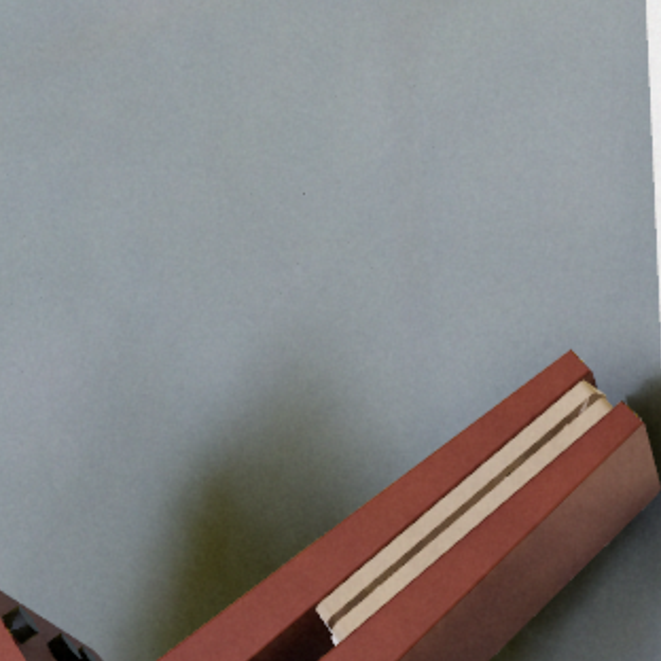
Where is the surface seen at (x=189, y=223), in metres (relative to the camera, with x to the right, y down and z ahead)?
(-0.023, -0.017, 0.265)

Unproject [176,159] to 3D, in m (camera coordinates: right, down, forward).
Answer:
(-0.025, -0.028, 0.267)

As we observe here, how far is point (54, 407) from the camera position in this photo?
0.29 metres

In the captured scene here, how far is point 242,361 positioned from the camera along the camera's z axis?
25.6 centimetres

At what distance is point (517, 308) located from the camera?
0.21m

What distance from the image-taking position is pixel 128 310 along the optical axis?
278 mm

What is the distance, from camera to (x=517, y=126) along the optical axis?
212mm

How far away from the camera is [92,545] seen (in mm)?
287

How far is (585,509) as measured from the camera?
0.18 meters

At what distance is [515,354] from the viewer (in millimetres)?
214

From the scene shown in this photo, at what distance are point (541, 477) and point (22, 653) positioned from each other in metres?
0.06

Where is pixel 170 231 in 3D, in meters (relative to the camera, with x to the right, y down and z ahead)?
(-0.026, -0.016, 0.269)

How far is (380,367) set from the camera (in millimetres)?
233
